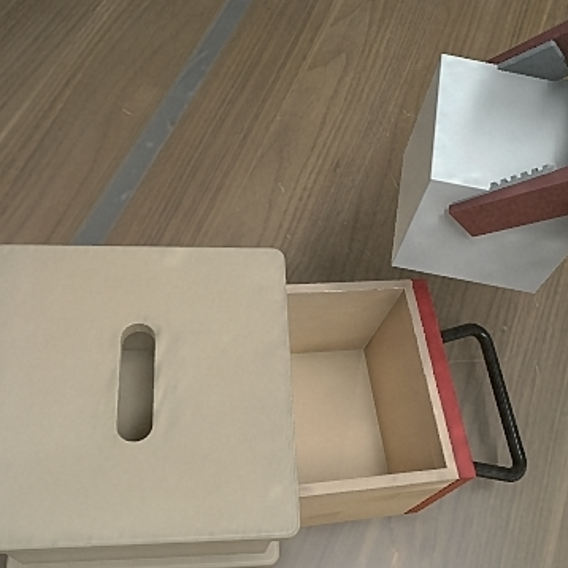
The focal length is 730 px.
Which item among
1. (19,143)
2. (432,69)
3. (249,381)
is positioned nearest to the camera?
(249,381)

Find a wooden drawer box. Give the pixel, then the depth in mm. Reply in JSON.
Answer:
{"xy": [168, 426], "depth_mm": 337}

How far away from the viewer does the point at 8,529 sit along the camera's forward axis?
308mm

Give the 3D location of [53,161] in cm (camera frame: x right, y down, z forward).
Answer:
(-16.8, -8.9, 53.6)

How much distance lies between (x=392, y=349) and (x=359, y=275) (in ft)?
0.33

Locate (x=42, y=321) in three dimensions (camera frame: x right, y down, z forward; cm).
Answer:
(-11.7, 1.8, 35.5)

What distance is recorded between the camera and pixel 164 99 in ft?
1.89

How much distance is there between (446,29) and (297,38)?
0.14m

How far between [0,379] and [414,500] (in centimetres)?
22.4

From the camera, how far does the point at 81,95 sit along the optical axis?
0.57 metres

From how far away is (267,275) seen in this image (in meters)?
0.38

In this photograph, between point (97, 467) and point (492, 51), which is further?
point (492, 51)

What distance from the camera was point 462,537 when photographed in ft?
1.43

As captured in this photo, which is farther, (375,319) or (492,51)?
(492,51)

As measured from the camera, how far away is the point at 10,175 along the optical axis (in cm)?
52.6

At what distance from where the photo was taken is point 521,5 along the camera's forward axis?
26.55 inches

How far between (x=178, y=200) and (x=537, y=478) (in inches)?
12.24

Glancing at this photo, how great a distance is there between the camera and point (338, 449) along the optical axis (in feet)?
1.46
